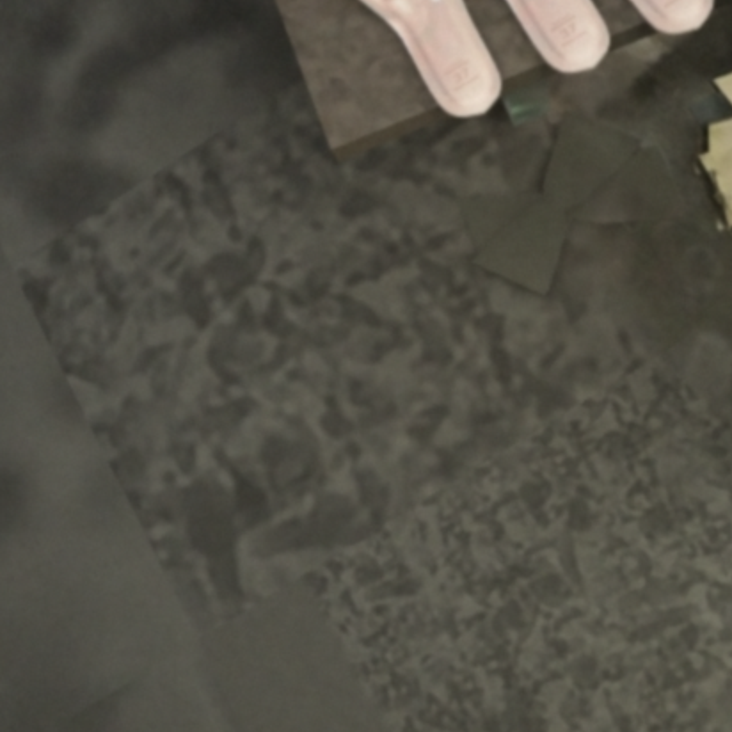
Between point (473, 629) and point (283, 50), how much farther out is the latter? 18 centimetres
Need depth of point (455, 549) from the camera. 111 centimetres
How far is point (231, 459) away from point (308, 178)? 31 centimetres
